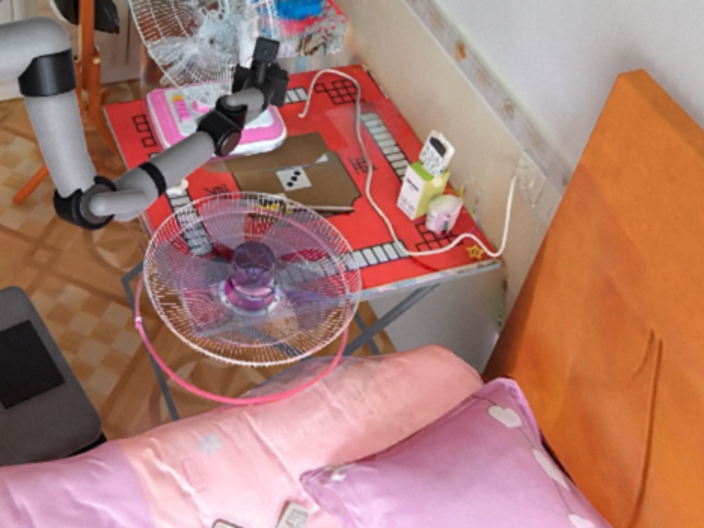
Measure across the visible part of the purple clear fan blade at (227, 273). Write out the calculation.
Actual span ≈ 31.7 cm
Endpoints: (158, 273), (318, 273)
Span in pixels = 318 - 158 = 160 px
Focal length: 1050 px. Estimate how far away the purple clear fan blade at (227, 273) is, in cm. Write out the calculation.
Distance = focal length * actual span / span in pixels = 1050 * 31.7 / 160 = 208.0 cm
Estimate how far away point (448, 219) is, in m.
2.217
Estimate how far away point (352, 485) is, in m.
1.834
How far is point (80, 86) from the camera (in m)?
2.899
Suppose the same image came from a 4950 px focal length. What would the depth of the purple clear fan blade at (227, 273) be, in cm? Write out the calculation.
Distance = focal length * actual span / span in pixels = 4950 * 31.7 / 160 = 980.7 cm
